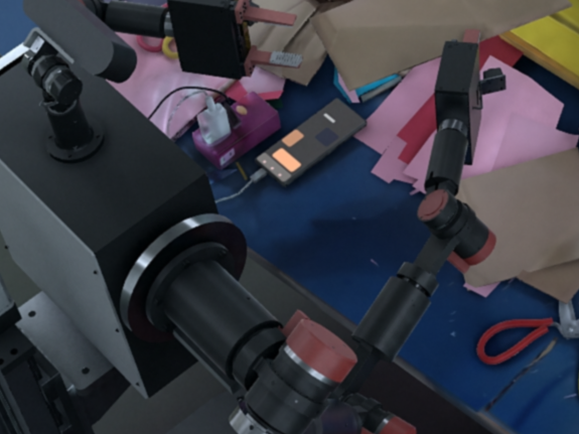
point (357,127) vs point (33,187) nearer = point (33,187)
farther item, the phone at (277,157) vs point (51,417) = the phone at (277,157)
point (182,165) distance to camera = 2.24 m
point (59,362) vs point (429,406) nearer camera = point (59,362)
